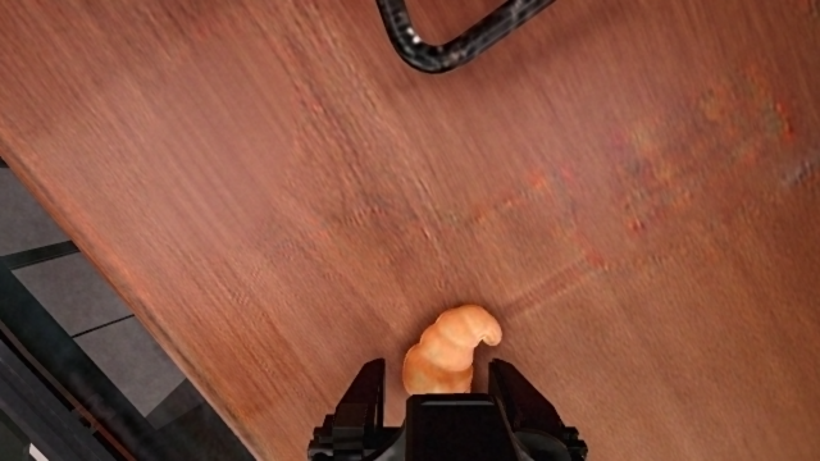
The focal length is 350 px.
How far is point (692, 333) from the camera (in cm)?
17.9
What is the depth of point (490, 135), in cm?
16.0
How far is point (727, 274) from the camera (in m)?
0.173
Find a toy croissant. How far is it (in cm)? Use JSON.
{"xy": [441, 357], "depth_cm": 15.9}
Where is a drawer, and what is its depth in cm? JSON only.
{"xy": [460, 50], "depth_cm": 11.6}
